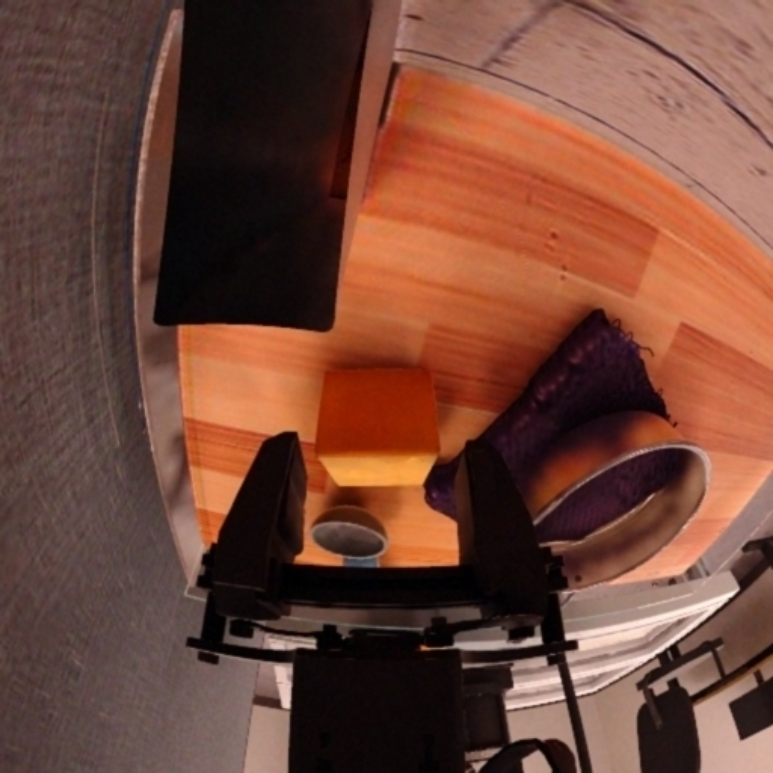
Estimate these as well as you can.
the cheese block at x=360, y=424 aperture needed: 3.8 cm.
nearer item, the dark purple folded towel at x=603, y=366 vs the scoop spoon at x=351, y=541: The dark purple folded towel.
